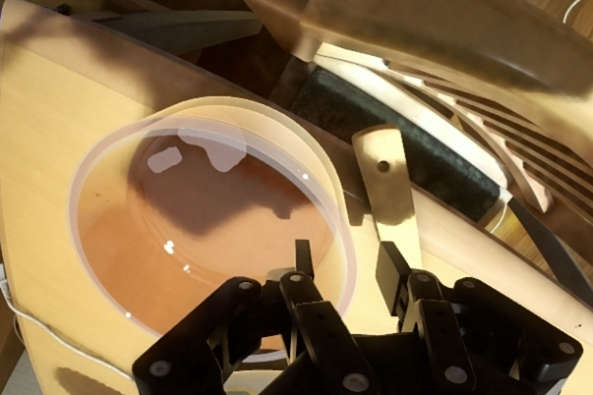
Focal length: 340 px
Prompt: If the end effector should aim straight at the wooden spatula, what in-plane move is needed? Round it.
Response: Right: 0.03 m, then up: 0.02 m

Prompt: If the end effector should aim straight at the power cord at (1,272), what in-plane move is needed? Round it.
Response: Left: 0.41 m, then down: 0.11 m

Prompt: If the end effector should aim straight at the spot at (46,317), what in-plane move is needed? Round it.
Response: Left: 0.33 m, then down: 0.16 m

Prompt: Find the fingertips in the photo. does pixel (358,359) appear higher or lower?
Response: Lower

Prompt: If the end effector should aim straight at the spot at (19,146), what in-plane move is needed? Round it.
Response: Left: 0.24 m, then up: 0.06 m

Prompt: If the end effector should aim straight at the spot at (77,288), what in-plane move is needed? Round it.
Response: Left: 0.24 m, then down: 0.09 m

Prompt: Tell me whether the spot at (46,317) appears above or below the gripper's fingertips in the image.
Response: Below

